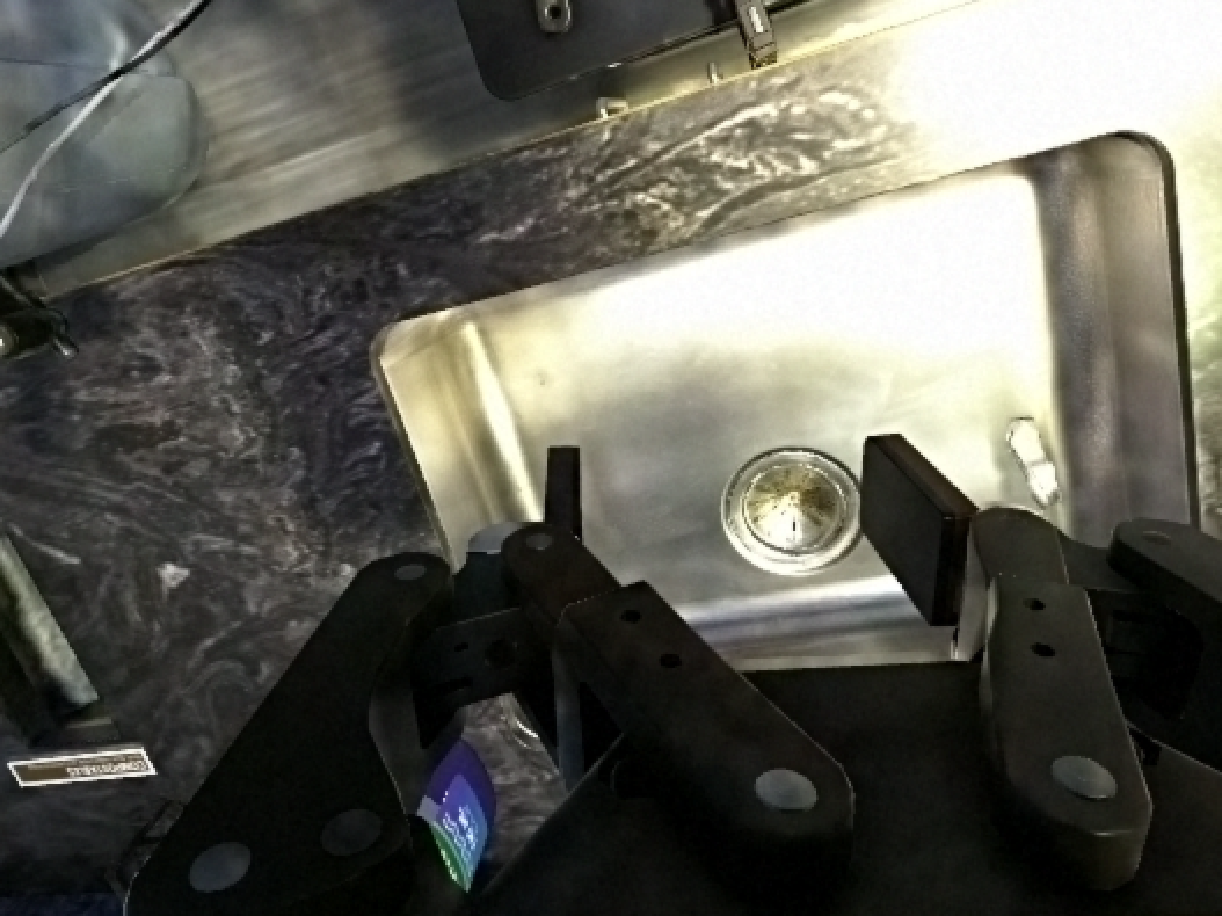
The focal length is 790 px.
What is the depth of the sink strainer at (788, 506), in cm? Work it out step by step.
True size ≈ 8.7 cm
Edge pixels: (747, 506), (844, 506)
Size in pixels = 844 − 747 = 97 px
Distance = focal length × true size / size in pixels = 790 × 8.7 / 97 = 70.9 cm
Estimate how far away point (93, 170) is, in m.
1.20
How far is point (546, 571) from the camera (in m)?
0.11
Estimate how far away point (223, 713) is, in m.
0.74
